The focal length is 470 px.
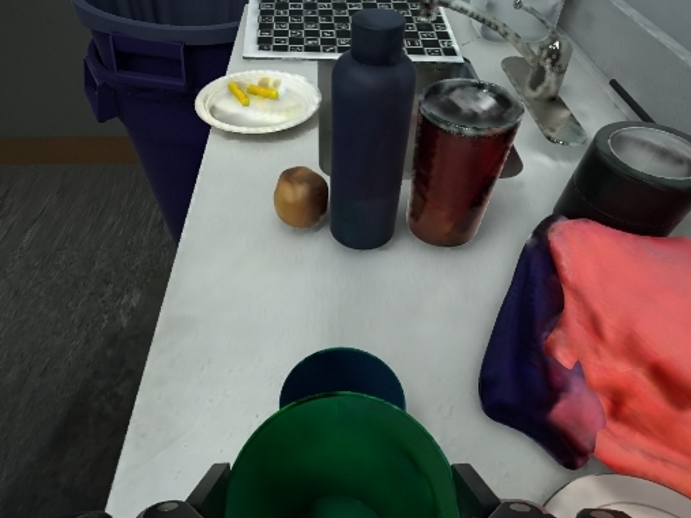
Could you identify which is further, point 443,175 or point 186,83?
point 186,83

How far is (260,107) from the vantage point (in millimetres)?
694

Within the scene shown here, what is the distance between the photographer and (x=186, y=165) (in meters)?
1.288

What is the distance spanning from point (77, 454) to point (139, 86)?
3.067 ft

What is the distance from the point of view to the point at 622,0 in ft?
2.463

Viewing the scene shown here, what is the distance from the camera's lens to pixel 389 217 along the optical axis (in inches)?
18.59

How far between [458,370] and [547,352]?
7.2 centimetres

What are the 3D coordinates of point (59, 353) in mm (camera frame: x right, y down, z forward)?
(-862, 285, 1388)

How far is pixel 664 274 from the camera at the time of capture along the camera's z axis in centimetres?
42.4

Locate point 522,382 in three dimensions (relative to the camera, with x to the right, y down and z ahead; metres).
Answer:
(0.140, 0.098, 0.373)

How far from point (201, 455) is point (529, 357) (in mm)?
270

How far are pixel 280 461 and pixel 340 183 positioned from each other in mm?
297

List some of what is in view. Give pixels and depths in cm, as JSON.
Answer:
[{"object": "pink purple cloth", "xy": [562, 406], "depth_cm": 35.8}, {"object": "red tumbler", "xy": [457, 173], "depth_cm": 42.4}, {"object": "black tape roll", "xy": [620, 153], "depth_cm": 50.9}, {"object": "white plate", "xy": [259, 120], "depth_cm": 66.8}, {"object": "dark blue bottle", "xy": [387, 104], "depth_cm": 37.5}]

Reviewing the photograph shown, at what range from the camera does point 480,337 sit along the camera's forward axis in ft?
1.394

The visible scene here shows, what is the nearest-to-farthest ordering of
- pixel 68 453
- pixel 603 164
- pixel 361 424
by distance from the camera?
pixel 361 424 < pixel 603 164 < pixel 68 453

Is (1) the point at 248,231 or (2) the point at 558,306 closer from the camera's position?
(2) the point at 558,306

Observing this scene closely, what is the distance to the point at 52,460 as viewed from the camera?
117.4cm

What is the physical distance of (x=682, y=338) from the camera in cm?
38.8
